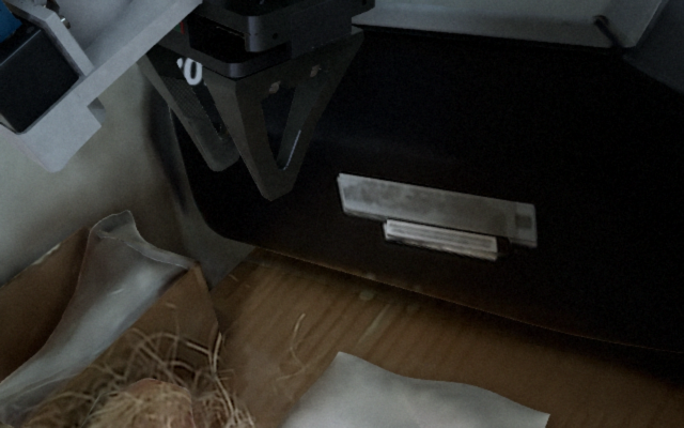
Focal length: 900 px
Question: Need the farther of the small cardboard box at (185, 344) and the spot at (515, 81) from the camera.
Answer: the small cardboard box at (185, 344)

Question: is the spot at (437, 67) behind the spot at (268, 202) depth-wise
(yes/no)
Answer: no

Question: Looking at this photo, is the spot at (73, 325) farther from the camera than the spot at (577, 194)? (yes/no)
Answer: yes

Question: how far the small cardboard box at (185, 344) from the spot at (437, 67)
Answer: 20.5cm

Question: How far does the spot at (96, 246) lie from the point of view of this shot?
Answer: 53.1cm

